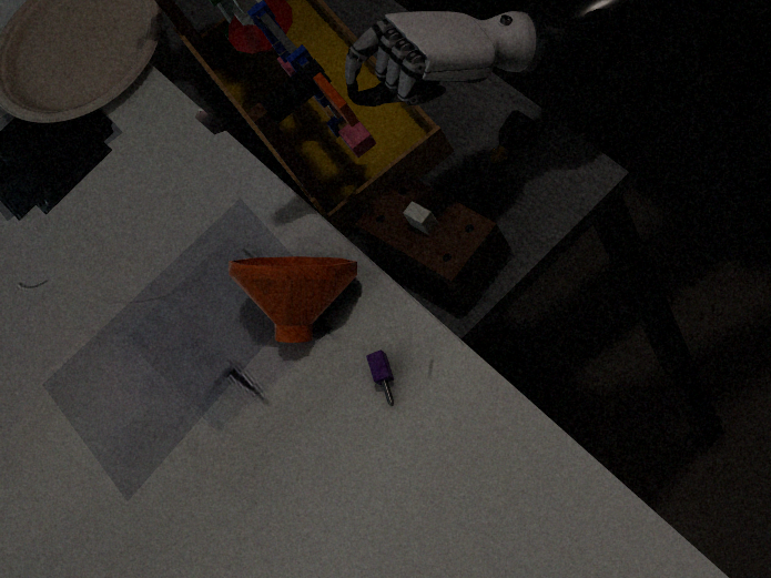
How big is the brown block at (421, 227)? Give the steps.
Real span ≈ 14.2 cm
Edges: (373, 199), (494, 271)
Apparent span = √((494 - 373)² + (271 - 199)²) = 141 px
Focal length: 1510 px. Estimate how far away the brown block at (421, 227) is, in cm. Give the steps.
Distance = focal length × real span / apparent span = 1510 × 14.2 / 141 = 152.1 cm
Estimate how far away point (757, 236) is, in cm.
209.2
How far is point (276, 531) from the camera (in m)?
1.387
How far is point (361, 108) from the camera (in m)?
1.629
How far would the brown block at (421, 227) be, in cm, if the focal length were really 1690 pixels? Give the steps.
Distance = focal length × real span / apparent span = 1690 × 14.2 / 141 = 170.2 cm
